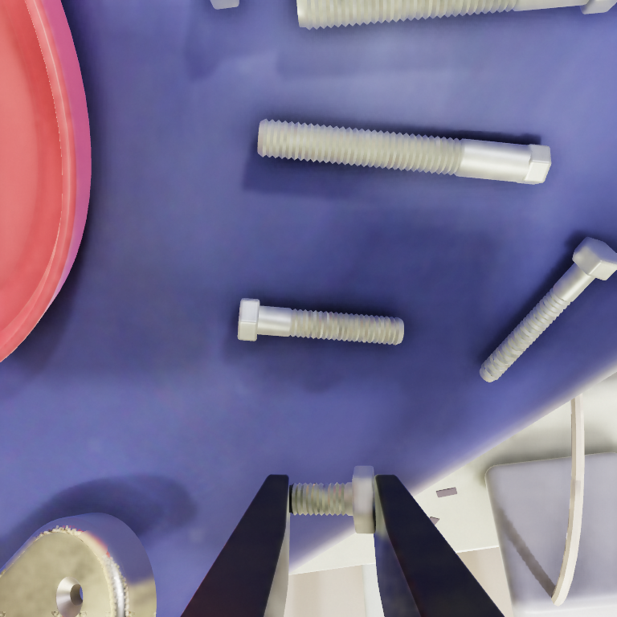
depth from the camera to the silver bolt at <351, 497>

97 millimeters.

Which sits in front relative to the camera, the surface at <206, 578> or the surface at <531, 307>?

The surface at <206, 578>.

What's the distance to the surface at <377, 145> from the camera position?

83 millimeters.

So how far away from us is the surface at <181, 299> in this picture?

106 millimeters.

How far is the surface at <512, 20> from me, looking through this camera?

77 millimeters.

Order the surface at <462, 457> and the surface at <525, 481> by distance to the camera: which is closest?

The surface at <462, 457>.

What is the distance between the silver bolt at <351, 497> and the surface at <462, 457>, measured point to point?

51 millimeters.

